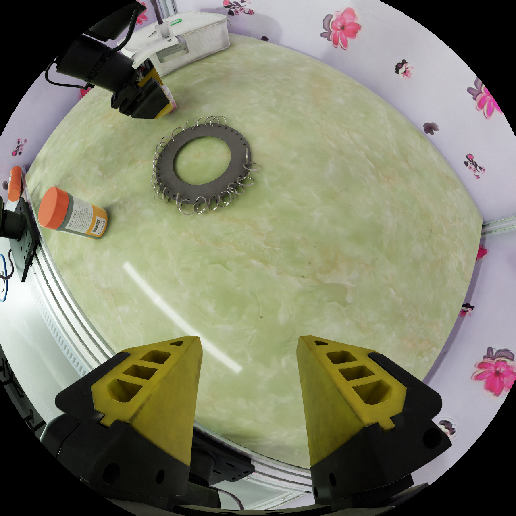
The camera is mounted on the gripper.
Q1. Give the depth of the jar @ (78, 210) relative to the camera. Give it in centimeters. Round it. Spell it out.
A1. seventeen centimetres

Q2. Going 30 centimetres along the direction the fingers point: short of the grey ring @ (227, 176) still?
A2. no

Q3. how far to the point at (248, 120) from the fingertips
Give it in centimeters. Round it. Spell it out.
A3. thirty-one centimetres

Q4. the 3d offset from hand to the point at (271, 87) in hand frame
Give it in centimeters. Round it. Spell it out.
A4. four centimetres to the right / twenty-seven centimetres up / twenty-nine centimetres forward

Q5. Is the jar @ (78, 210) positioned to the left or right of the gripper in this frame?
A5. left

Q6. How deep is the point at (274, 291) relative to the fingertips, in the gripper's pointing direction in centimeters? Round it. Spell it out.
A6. fourteen centimetres

